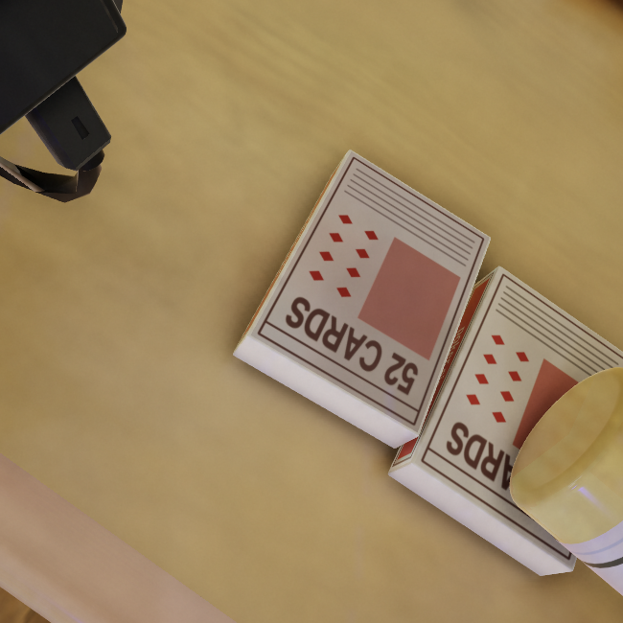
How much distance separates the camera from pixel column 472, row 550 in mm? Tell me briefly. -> Pixel column 472, row 550 sits about 258 mm away.
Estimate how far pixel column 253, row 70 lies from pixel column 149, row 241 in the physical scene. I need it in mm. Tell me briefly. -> My estimate is 93 mm.
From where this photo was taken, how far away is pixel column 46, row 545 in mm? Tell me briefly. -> About 215 mm from the camera.
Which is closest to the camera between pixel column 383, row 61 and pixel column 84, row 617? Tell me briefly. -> Pixel column 84, row 617 is nearer the lens.
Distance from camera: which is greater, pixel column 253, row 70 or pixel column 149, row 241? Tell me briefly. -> Pixel column 253, row 70 sits farther back.
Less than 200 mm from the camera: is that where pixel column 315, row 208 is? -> No
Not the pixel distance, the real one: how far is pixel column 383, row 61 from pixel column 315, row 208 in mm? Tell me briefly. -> 103 mm or so.
